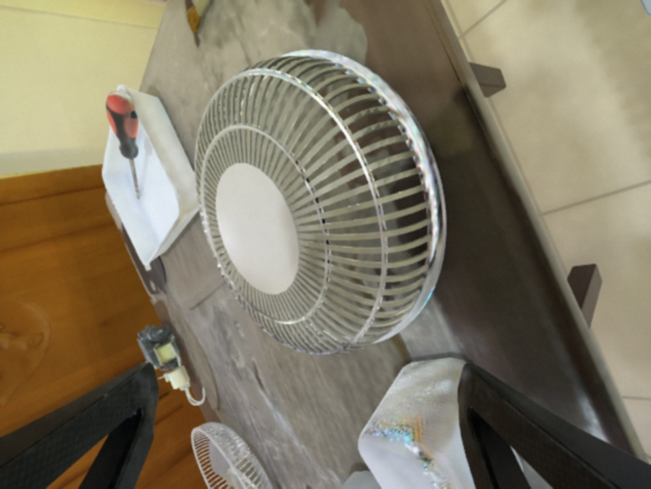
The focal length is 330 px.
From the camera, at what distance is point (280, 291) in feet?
0.694

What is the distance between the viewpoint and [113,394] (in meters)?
0.079

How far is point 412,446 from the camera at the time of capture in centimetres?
15.2

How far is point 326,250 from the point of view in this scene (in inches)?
6.71

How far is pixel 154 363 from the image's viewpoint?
553 mm

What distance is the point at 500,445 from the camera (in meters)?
0.088

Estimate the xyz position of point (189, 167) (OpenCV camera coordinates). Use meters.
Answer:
(-0.144, -0.082, 0.346)

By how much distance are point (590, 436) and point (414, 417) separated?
0.113 meters

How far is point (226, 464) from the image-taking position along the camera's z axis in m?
0.517

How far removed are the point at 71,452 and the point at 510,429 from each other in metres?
0.094

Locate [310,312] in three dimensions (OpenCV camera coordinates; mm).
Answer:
(-9, 41, 196)

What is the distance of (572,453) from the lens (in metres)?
0.059

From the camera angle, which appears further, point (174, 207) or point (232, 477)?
point (232, 477)

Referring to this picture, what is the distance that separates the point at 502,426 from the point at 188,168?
1.144 ft

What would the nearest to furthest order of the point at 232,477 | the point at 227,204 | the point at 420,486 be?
the point at 420,486, the point at 227,204, the point at 232,477

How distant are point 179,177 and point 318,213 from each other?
8.88 inches

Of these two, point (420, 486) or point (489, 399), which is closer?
point (489, 399)
